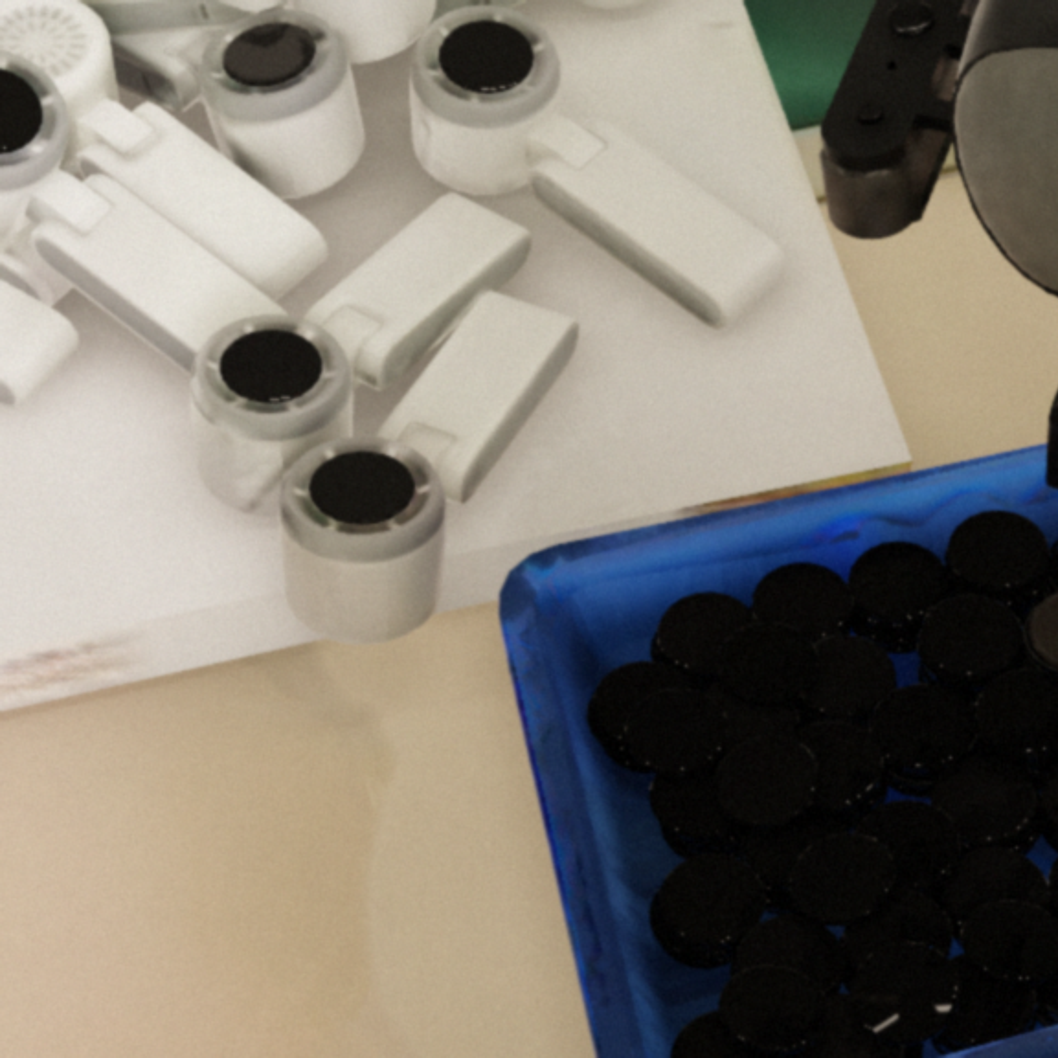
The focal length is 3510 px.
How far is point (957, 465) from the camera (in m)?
1.29
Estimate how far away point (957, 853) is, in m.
1.20
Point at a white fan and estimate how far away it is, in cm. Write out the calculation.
Location: (472, 76)
Opposite edges: (418, 38), (728, 325)
Apparent span = sqrt((728 - 418)^2 + (325 - 38)^2) = 422 px
Actual span: about 16.7 cm
Depth = focal length * actual span / apparent span = 3510 * 16.7 / 422 = 138.9 cm
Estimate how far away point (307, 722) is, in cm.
127.9
